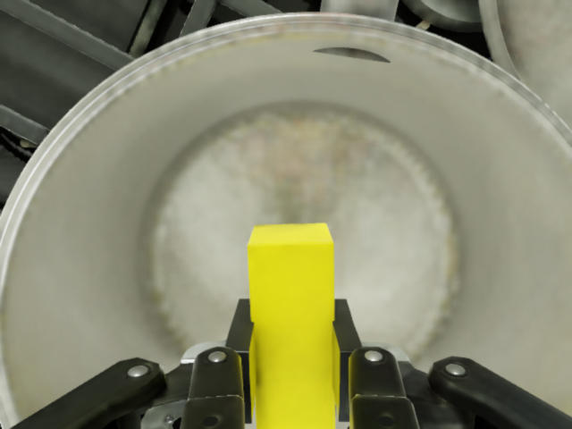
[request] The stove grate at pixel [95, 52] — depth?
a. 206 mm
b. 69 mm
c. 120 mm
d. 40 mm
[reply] a. 206 mm
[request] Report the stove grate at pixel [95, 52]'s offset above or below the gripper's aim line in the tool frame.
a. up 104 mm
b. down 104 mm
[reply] a. up 104 mm
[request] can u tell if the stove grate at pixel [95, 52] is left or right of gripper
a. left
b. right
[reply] a. left
